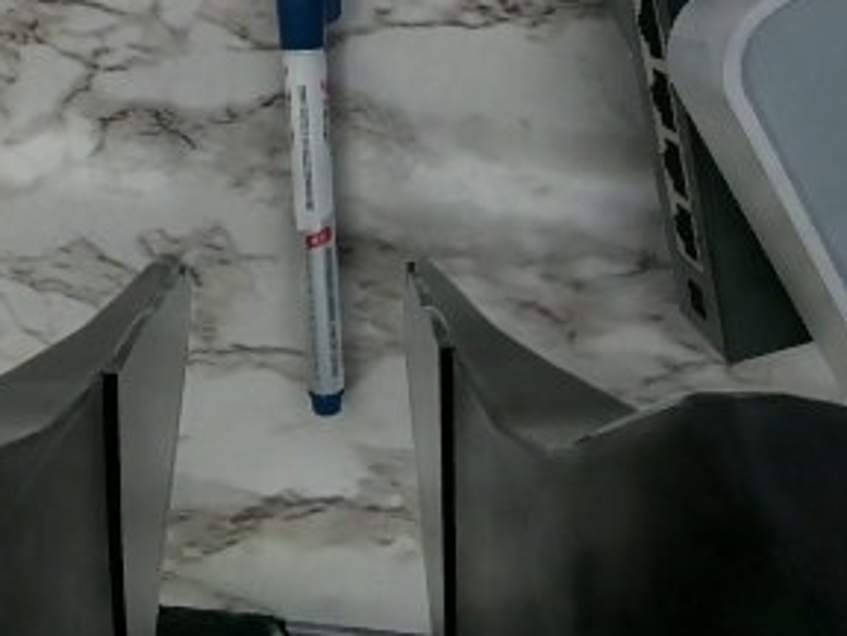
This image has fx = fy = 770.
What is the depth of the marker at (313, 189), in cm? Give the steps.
True size ~ 9.8 cm
Opposite edges: (303, 50), (331, 415)
Size in pixels = sqrt((331 - 303)**2 + (415 - 50)**2) = 366 px
Depth = focal length * true size / size in pixels = 770 * 9.8 / 366 = 20.6 cm
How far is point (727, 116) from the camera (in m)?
0.12
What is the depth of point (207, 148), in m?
0.20
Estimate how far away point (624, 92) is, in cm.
19.1
